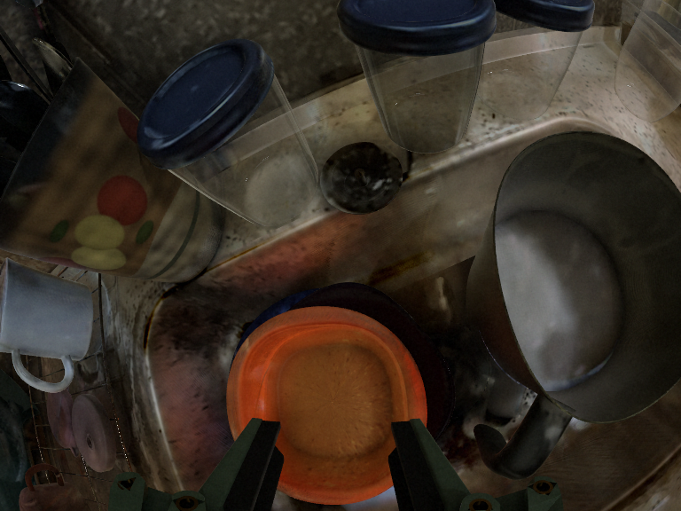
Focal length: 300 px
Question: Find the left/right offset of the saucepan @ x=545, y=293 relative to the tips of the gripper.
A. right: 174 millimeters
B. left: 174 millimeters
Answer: A

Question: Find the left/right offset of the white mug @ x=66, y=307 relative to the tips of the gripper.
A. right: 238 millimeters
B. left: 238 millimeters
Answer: B

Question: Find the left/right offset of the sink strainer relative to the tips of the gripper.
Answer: Right: 7 millimeters.

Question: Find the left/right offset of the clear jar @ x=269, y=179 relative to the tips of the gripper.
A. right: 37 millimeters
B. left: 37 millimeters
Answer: B

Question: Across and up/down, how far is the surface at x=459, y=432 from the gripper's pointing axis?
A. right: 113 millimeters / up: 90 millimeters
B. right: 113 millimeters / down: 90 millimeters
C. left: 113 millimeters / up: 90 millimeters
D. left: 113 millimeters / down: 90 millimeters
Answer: B

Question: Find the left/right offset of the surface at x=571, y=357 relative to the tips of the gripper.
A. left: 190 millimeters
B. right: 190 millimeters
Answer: B

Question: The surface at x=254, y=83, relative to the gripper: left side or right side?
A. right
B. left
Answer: B

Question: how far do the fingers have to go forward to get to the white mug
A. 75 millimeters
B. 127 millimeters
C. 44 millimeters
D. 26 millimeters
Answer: A

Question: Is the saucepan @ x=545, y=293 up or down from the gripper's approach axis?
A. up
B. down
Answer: A

